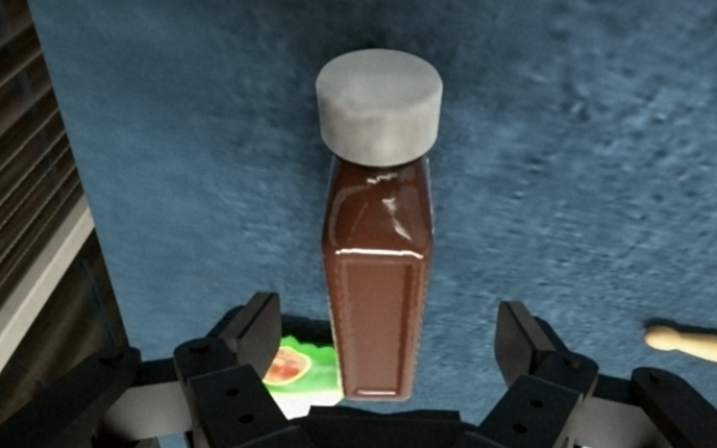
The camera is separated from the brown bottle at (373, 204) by 139 mm.
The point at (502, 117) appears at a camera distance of 171 mm.
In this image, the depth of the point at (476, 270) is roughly 235 mm.
